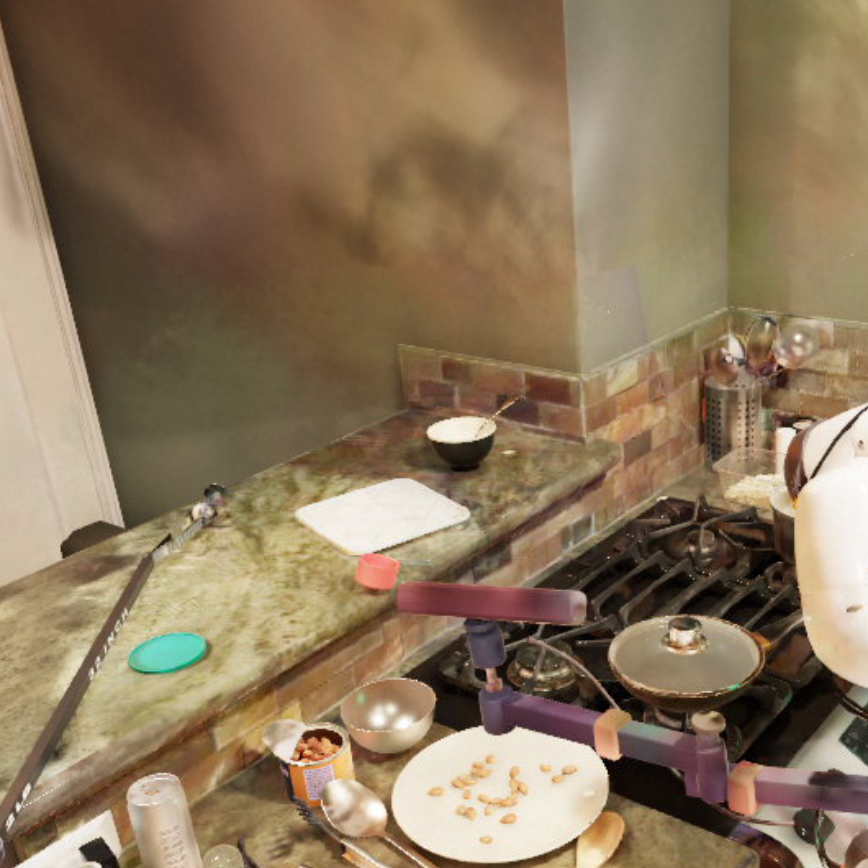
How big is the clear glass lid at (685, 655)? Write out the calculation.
Physical span: about 19.2 cm
Endpoints: (609, 655), (759, 655)
Span in pixels = 759 - 609 = 150 px
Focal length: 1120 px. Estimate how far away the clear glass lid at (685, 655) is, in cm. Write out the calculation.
Distance from the camera = focal length * physical span / span in pixels = 1120 * 19.2 / 150 = 143.4 cm
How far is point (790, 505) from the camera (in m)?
1.829
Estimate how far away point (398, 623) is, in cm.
162.3
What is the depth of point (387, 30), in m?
1.864
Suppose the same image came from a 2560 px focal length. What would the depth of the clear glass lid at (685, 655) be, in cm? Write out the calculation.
Distance from the camera = focal length * physical span / span in pixels = 2560 * 19.2 / 150 = 327.7 cm
